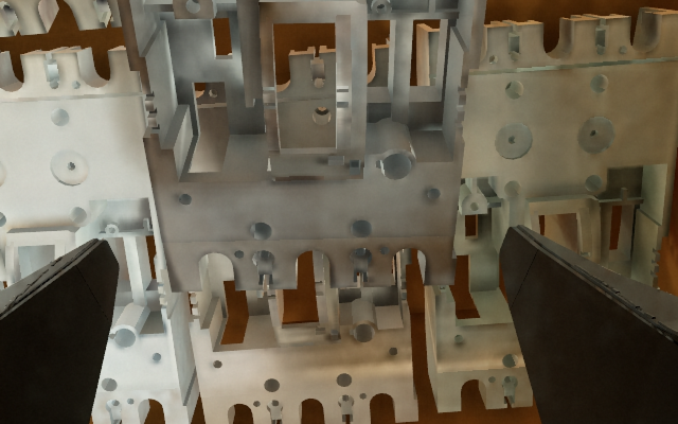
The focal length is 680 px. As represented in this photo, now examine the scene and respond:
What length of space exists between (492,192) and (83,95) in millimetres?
133

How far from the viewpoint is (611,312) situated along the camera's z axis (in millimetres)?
102

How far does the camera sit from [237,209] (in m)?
0.167

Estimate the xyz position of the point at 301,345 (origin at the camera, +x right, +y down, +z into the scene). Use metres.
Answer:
(-0.013, 0.045, 0.231)

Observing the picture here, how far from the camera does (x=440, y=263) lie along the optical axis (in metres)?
0.178

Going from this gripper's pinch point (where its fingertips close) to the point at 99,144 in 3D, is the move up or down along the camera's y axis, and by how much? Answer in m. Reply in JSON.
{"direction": "up", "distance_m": 0.023}

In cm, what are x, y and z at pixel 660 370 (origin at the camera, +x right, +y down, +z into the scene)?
(4.2, 2.1, 8.9)

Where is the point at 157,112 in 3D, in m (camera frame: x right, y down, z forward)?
(-0.041, -0.022, 0.154)

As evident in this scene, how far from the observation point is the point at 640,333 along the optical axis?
0.308 ft

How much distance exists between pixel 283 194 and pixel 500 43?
0.081 metres

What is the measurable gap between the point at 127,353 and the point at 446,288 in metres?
0.110

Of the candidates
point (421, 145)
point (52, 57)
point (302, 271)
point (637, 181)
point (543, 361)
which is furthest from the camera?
point (302, 271)

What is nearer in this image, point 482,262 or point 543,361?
point 543,361

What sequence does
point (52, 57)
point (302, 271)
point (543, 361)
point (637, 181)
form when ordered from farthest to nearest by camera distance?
point (302, 271) → point (637, 181) → point (52, 57) → point (543, 361)

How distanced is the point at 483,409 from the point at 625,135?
11.3cm

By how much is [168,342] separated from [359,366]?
65mm

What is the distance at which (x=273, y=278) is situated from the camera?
0.179 m

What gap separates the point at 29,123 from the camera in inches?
7.97

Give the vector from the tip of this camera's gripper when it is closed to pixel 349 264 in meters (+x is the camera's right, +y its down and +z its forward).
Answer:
(0.009, 0.011, 0.031)

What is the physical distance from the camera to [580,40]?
0.197 metres

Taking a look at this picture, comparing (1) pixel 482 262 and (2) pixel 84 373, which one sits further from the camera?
(1) pixel 482 262

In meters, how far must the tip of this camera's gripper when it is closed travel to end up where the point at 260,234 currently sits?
0.031

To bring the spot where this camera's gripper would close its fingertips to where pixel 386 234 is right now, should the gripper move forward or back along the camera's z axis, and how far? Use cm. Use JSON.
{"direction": "forward", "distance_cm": 2.6}

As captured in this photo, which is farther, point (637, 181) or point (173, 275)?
point (637, 181)

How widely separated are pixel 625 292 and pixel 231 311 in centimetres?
20.9

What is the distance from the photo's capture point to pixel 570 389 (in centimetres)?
12.0

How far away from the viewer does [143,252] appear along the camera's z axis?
0.240 metres
